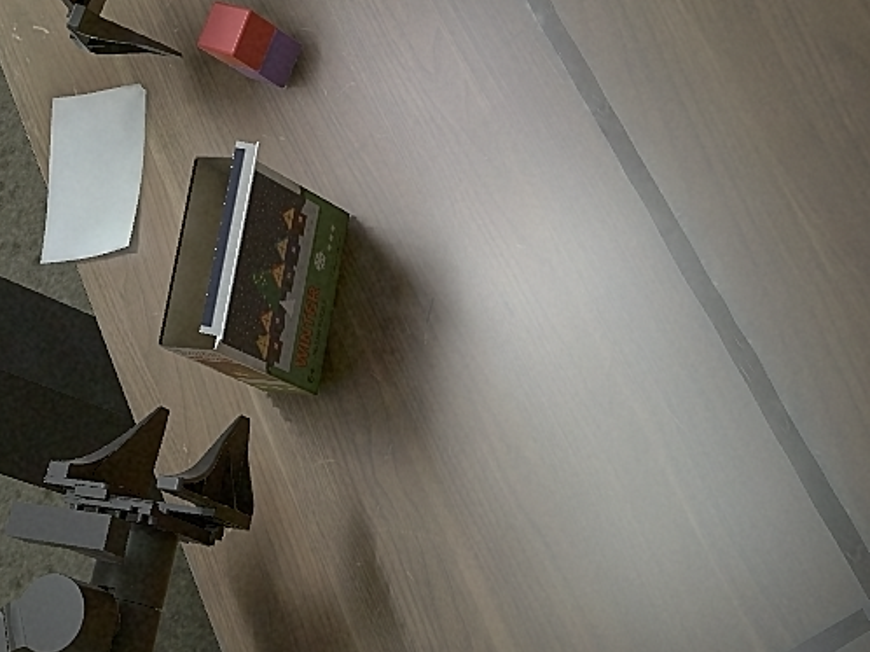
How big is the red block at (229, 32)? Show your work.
True span: about 5.6 cm
Endpoints: (206, 23), (268, 48)
Apparent span = sqrt((268 - 206)^2 + (48 - 23)^2) = 67 px
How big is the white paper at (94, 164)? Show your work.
True span: about 15.5 cm
Endpoints: (88, 256), (100, 90)
Apparent span = sqrt((100 - 88)^2 + (256 - 90)^2) = 166 px
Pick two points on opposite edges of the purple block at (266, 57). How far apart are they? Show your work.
True span: about 4.8 cm
Endpoints: (254, 78), (282, 31)
Apparent span = sqrt((282 - 254)^2 + (78 - 31)^2) = 55 px
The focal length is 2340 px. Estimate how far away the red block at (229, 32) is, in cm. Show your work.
Distance = focal length * true span / apparent span = 2340 * 5.6 / 67 = 195.6 cm
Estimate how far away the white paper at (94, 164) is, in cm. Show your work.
Distance = focal length * true span / apparent span = 2340 * 15.5 / 166 = 218.5 cm
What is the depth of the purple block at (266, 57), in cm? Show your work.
Distance = focal length * true span / apparent span = 2340 * 4.8 / 55 = 204.2 cm
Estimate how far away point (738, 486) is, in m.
1.653
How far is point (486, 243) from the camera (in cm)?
182.4
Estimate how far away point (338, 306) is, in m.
1.885
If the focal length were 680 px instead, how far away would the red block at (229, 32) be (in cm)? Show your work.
Distance = focal length * true span / apparent span = 680 * 5.6 / 67 = 56.8 cm
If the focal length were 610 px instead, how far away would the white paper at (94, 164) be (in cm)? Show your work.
Distance = focal length * true span / apparent span = 610 * 15.5 / 166 = 57.0 cm
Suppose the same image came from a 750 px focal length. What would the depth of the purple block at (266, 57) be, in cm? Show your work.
Distance = focal length * true span / apparent span = 750 * 4.8 / 55 = 65.5 cm
